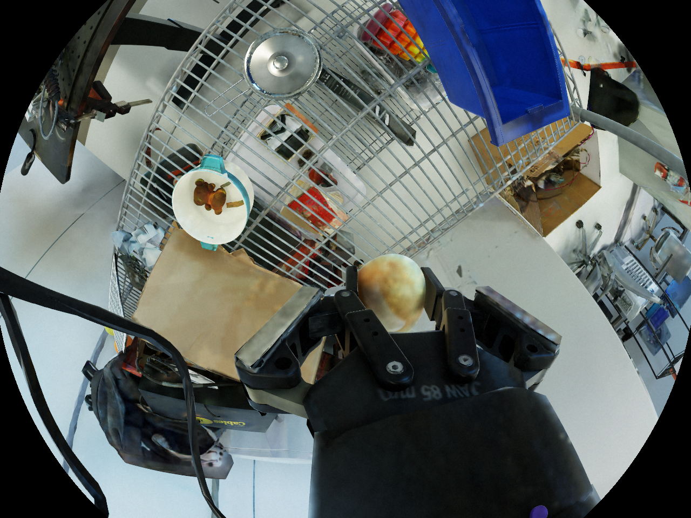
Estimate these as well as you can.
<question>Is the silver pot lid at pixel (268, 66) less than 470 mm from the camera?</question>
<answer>yes</answer>
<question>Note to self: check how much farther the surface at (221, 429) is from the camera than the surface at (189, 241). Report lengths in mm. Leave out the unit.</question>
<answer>156</answer>
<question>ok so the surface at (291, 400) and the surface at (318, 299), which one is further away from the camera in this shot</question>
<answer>surface at (318, 299)</answer>
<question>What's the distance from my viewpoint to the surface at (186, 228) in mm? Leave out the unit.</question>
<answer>324</answer>
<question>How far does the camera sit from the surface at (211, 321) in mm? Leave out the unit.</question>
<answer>362</answer>
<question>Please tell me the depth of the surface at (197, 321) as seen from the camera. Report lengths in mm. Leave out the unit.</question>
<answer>346</answer>
